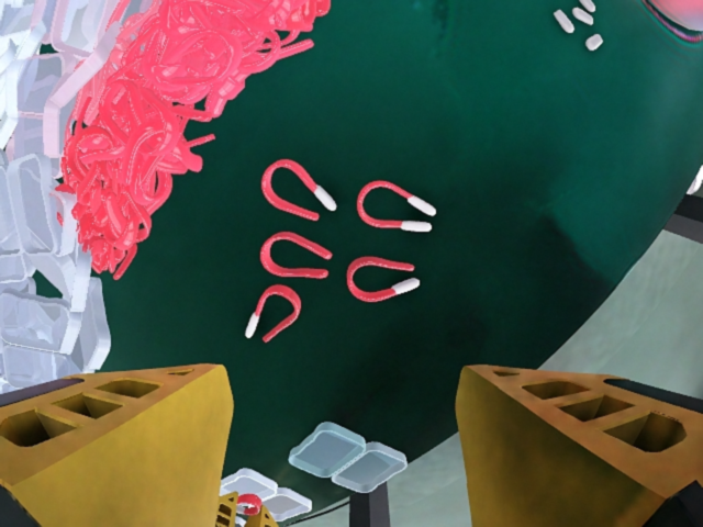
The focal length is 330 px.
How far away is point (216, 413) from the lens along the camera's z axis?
0.212ft

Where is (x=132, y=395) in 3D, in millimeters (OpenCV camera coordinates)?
(-44, 26, 52)

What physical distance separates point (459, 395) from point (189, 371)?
6.3 cm

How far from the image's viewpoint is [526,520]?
3.3cm

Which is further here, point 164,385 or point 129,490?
point 164,385

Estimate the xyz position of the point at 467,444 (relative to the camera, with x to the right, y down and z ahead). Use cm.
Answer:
(2.7, 4.1, 6.4)

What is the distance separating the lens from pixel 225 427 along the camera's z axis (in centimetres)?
6.9

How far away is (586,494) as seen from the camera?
0.023m

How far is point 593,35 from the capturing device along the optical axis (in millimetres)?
126

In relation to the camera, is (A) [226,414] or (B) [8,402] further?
(A) [226,414]

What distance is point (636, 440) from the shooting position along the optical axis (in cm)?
3.0

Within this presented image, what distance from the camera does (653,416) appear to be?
28 mm

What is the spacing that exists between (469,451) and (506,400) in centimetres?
2.5

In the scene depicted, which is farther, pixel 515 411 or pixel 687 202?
pixel 687 202

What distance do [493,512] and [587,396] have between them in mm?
27

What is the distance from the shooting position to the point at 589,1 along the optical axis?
117mm

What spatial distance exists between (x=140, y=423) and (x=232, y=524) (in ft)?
0.765
